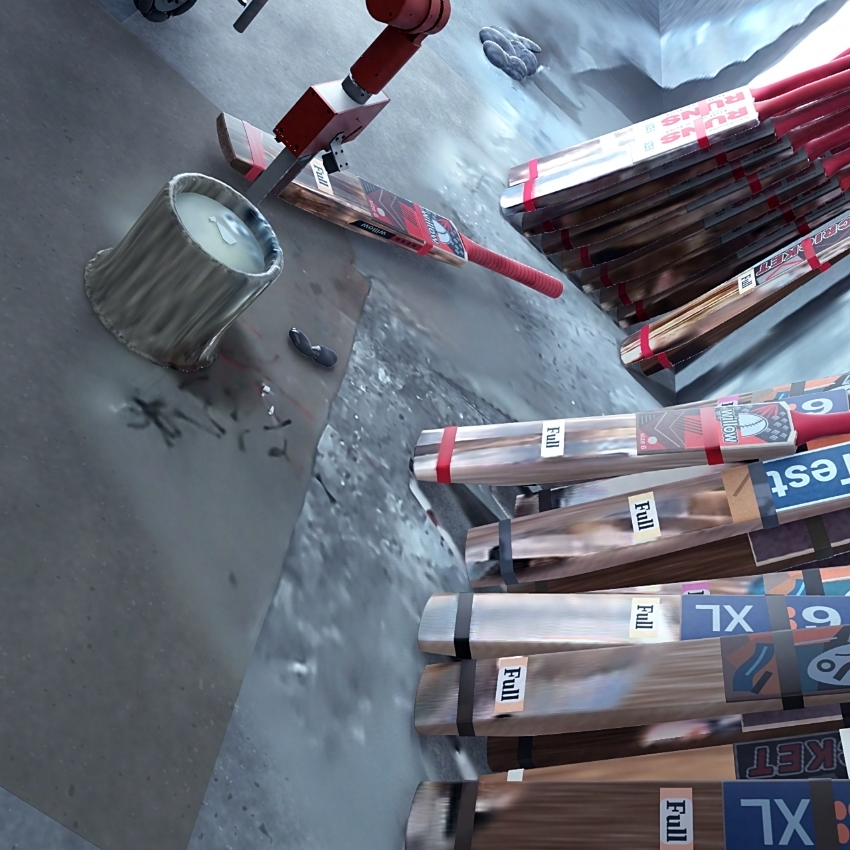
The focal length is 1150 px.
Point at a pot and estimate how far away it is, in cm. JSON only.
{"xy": [145, 301], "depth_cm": 145.0}
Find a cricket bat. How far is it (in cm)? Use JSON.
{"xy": [339, 206], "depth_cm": 197.8}
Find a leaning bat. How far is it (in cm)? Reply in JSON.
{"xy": [550, 459], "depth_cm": 168.7}
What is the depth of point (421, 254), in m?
2.14
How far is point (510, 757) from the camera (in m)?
1.45
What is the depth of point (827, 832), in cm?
117.5
